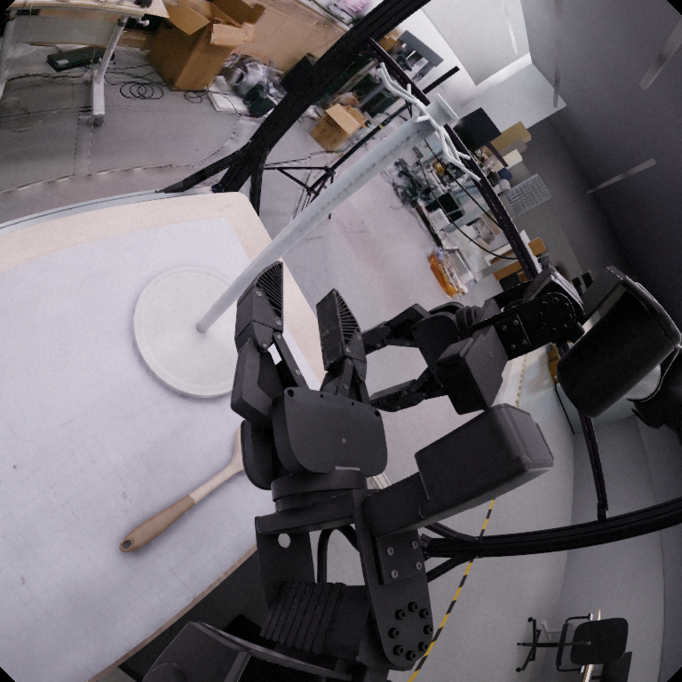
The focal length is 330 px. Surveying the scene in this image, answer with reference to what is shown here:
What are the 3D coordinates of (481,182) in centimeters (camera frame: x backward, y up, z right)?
(-84.0, 48.0, 42.6)

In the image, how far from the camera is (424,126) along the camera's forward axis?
0.620ft

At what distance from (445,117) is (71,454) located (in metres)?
0.494

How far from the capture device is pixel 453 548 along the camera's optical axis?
1301 mm

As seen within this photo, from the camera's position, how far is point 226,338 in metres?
0.477

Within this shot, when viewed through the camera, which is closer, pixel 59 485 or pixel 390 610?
pixel 390 610

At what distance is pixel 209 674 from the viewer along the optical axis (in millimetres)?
66

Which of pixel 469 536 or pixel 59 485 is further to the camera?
pixel 469 536

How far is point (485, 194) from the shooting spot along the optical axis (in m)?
0.842

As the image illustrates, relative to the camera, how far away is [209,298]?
47.8cm

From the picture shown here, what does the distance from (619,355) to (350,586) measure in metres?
0.271

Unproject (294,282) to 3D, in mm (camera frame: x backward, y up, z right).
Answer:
(-670, 122, -98)

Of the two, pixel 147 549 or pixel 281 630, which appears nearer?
pixel 281 630

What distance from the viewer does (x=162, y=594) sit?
27.4 cm

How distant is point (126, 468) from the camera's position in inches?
12.49

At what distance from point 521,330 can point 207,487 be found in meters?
0.400

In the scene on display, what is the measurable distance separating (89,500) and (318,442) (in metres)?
0.331
